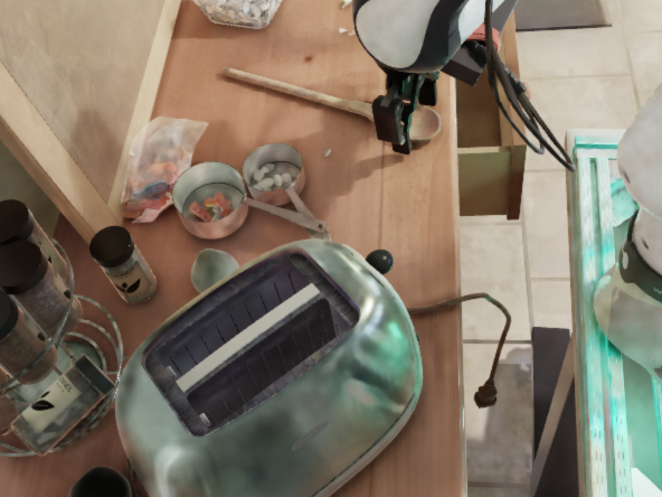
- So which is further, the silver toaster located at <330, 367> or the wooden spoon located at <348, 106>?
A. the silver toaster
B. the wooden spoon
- B
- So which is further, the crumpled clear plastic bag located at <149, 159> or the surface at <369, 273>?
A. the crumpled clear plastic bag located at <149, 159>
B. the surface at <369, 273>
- A
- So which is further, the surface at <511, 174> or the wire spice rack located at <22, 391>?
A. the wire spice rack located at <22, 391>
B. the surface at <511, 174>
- B
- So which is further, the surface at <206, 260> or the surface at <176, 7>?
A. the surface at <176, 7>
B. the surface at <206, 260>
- A
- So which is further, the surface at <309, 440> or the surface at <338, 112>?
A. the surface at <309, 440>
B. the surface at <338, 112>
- B
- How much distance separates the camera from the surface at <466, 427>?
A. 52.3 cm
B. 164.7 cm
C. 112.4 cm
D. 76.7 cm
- B
